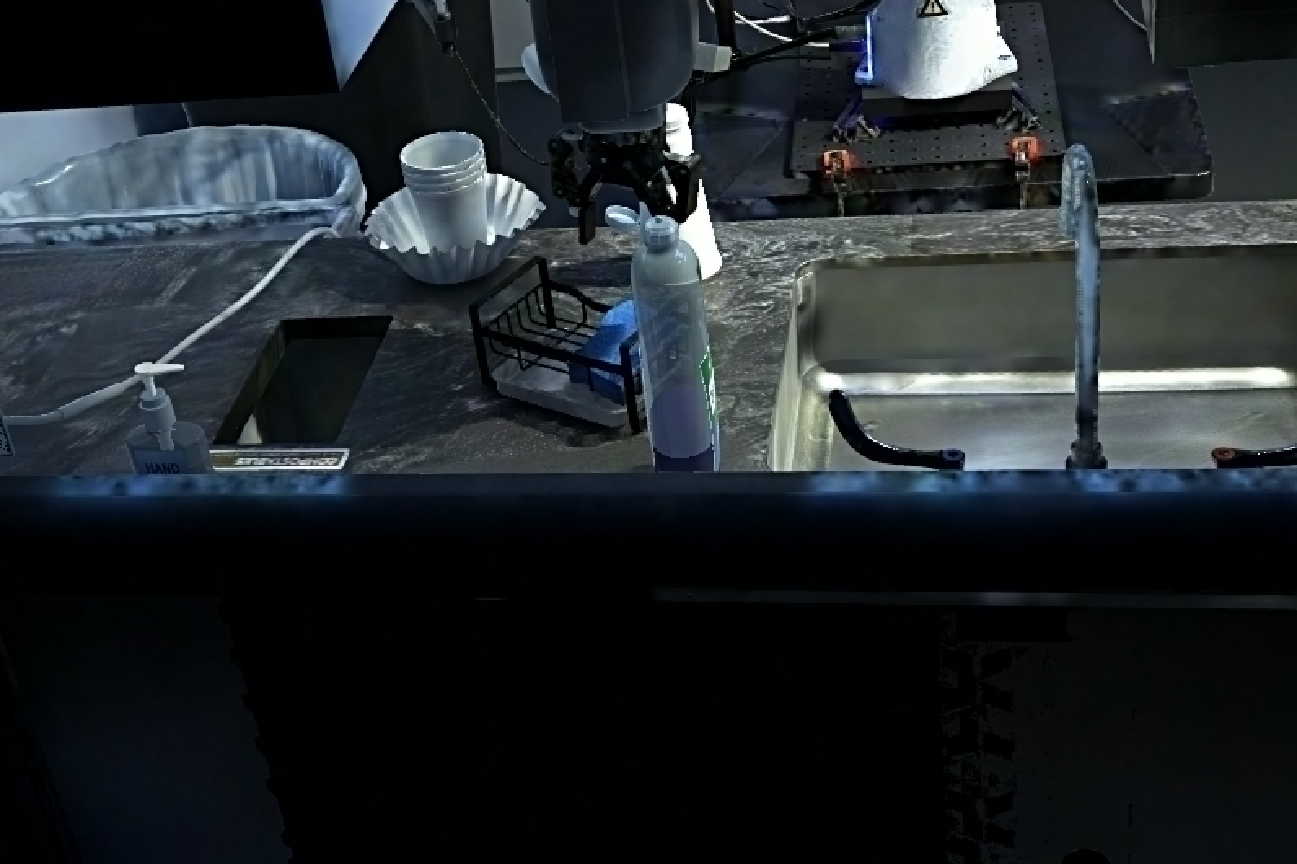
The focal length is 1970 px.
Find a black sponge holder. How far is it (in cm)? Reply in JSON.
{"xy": [484, 370], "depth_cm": 189.0}
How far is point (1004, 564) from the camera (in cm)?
151.5
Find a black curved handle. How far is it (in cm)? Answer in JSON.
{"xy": [913, 458], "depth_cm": 159.1}
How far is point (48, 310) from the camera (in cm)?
218.7
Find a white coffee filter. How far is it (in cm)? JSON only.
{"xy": [406, 233], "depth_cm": 215.8}
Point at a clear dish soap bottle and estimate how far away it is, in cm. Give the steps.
Location: (686, 416)
Edges: (640, 362), (710, 354)
Span in pixels = √((710 - 640)² + (362 - 354)²) = 70 px
Real span ≈ 5.7 cm
Distance = focal length · real span / span in pixels = 1970 · 5.7 / 70 = 160.4 cm
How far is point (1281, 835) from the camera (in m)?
1.613
